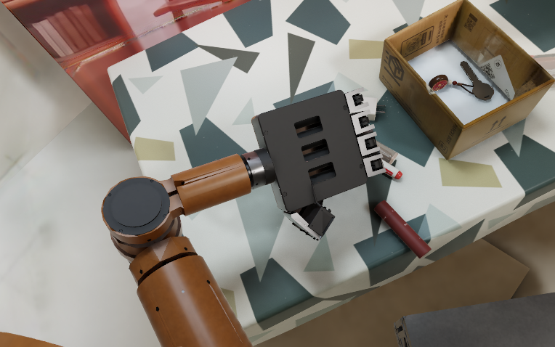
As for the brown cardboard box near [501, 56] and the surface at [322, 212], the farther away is the brown cardboard box near [501, 56].
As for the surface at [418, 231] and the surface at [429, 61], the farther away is the surface at [429, 61].
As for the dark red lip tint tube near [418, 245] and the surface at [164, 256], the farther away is the dark red lip tint tube near [418, 245].
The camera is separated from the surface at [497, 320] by 25.5 inches.
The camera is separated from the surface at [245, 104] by 30.5 inches.
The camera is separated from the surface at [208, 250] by 25.8 inches.
